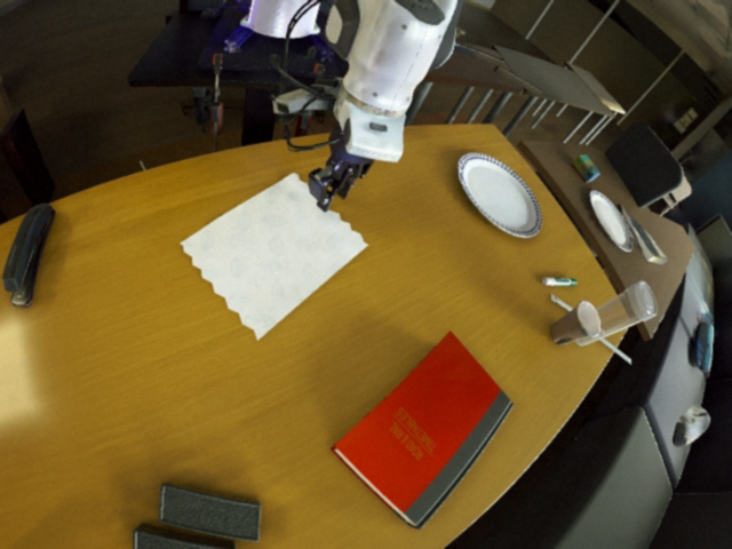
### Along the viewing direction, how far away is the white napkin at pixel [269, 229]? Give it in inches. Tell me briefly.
20.3 inches, roughly.

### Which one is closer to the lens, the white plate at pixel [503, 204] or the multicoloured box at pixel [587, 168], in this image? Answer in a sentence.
The white plate is closer.

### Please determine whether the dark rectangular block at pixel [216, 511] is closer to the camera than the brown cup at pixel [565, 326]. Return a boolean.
True

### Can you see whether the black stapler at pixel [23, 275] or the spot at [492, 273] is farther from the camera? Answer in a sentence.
That's the spot at [492, 273].

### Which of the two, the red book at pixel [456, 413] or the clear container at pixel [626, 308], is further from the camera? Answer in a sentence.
That's the clear container.

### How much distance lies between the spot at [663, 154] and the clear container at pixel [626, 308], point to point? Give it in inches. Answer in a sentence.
I'd say 48.0 inches.

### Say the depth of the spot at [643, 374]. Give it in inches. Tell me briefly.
About 50.0 inches.

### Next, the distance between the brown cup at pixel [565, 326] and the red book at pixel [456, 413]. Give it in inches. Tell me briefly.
Roughly 12.7 inches in a straight line.

